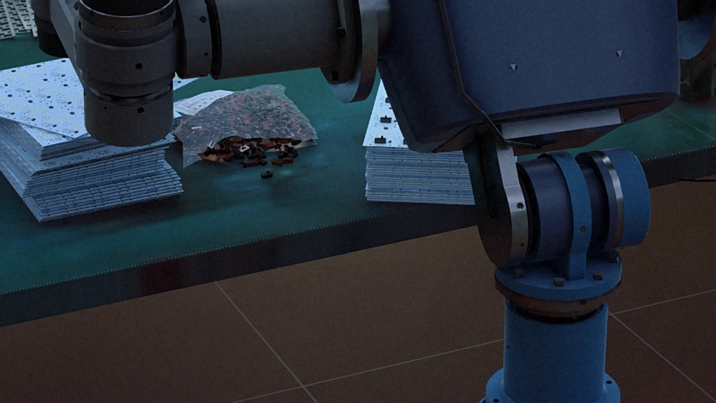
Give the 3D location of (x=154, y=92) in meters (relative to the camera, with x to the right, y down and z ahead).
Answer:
(-0.188, -0.101, 1.821)

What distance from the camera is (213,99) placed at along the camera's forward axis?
8.008 feet

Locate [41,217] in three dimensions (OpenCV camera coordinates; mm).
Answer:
(-353, 18, 2194)

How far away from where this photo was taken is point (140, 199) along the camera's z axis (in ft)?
7.33

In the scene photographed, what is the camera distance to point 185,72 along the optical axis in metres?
1.81

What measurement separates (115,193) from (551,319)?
0.58 meters

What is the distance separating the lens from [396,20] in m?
1.83

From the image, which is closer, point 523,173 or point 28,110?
point 523,173

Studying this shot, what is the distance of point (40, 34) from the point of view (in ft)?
6.73

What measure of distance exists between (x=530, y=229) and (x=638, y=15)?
0.23m

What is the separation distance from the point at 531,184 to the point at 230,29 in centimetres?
31.6

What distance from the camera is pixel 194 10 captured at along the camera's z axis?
179.4cm

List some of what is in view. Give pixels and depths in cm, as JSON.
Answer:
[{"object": "strip board", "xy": [21, 12], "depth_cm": 282.7}]

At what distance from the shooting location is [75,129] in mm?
2176

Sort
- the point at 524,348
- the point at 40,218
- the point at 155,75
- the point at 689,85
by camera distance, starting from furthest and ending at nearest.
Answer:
1. the point at 689,85
2. the point at 40,218
3. the point at 524,348
4. the point at 155,75

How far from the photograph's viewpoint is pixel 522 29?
1.82m

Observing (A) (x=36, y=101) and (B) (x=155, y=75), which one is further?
(A) (x=36, y=101)

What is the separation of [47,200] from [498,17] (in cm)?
63.3
